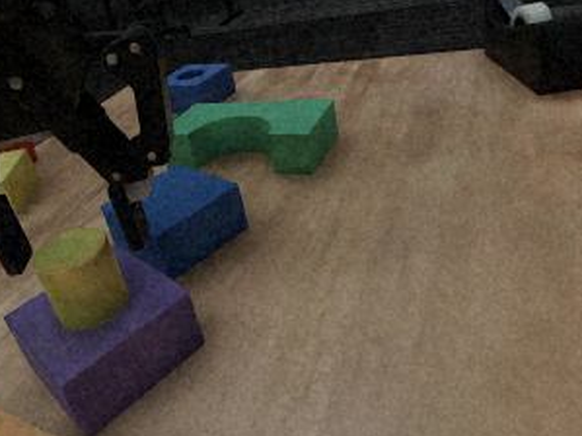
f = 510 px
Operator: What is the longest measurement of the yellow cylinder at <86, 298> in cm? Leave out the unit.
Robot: 5.2
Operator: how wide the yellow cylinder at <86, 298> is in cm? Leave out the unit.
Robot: 3.6
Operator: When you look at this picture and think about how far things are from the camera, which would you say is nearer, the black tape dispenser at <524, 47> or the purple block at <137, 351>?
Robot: purple block
